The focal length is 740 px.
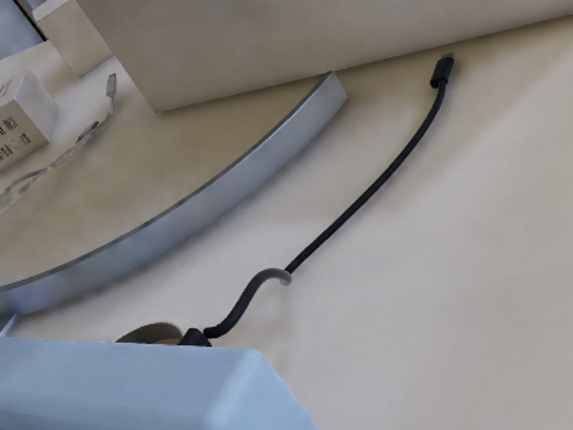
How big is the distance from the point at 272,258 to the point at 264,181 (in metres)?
0.08

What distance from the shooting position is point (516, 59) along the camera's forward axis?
40.2 centimetres

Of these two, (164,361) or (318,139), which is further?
(318,139)

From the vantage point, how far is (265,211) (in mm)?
413

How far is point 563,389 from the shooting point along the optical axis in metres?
0.22

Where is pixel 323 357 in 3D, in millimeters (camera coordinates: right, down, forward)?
(15, 57, 291)

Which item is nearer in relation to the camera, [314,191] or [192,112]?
[314,191]

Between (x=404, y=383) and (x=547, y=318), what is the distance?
0.179 ft

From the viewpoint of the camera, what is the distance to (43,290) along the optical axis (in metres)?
0.45

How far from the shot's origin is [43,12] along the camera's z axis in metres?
0.92

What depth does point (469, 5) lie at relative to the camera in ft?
1.43

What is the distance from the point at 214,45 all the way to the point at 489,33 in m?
0.21

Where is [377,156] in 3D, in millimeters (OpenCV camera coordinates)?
(49, -31, 396)

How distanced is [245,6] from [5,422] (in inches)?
13.51

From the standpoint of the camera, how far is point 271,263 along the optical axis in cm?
36.7

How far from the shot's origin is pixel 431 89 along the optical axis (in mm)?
425

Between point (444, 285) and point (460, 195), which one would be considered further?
point (460, 195)
